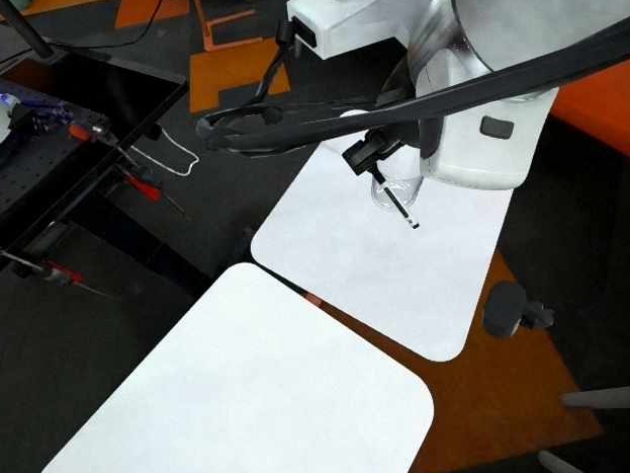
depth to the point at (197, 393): 384 millimeters.
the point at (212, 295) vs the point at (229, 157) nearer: The point at (212, 295).
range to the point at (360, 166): 271 millimeters.
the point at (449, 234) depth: 460 millimeters.
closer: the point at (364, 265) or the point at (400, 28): The point at (400, 28).
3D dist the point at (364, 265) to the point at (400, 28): 316 millimeters.
